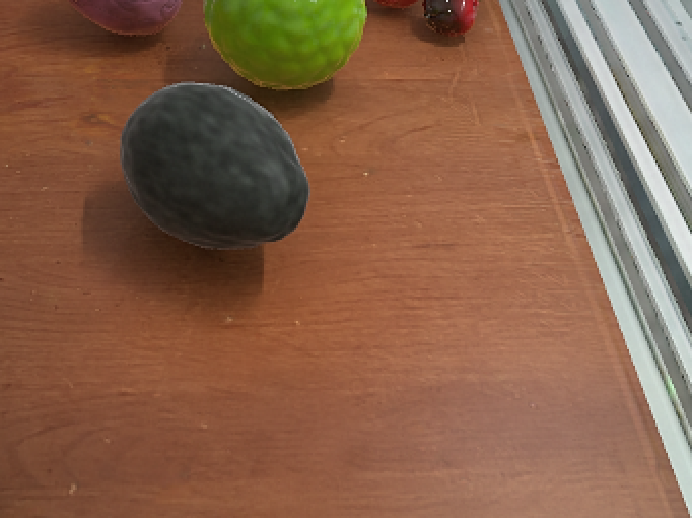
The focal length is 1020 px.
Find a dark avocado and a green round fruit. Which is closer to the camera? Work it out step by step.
Dark avocado: at (181, 155), depth ≈ 35.3 cm
Green round fruit: at (262, 1), depth ≈ 42.6 cm
Compare the depths: 35.3 < 42.6
Closer to the camera: dark avocado
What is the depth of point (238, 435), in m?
0.34
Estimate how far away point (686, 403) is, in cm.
38.3
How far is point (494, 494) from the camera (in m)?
0.33
